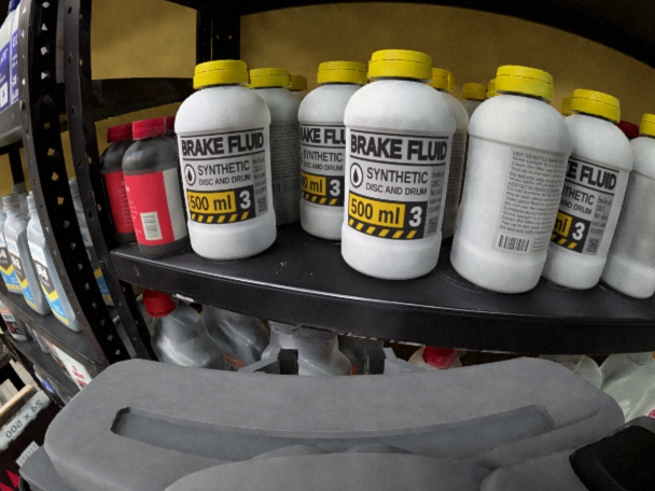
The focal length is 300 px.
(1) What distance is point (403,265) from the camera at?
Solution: Point (403,265) sits about 20.1 centimeters away.
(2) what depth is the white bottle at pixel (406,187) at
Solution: The white bottle at pixel (406,187) sits about 17.9 centimeters away.
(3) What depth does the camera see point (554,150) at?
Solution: It's about 14.0 centimeters away.
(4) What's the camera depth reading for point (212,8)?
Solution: Approximately 34.4 centimeters.
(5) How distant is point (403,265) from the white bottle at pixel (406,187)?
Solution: Close to 5.4 centimeters.
